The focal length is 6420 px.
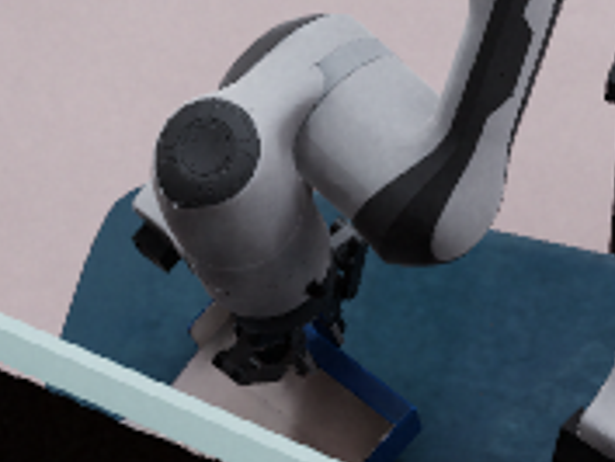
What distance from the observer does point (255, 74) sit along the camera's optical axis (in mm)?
3976

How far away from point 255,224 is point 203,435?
84.3 cm

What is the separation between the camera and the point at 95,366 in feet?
10.255

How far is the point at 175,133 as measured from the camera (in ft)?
12.955

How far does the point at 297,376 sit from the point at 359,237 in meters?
0.151

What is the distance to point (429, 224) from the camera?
3943mm

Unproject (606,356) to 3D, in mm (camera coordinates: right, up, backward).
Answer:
(201, -84, -4335)

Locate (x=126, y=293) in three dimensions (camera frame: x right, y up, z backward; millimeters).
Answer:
(-123, -42, -4358)

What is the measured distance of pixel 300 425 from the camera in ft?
14.017

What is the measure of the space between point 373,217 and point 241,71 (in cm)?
13.2

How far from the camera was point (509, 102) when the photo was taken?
12.903 feet

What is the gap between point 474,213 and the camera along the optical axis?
12.983 ft

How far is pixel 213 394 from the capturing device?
4.297m

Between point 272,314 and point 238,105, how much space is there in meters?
0.187

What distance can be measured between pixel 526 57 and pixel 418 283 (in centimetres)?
47.2

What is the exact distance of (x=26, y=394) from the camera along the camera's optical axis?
316.2 centimetres

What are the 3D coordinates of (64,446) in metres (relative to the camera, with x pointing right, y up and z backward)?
(-0.121, -0.107, -3.183)
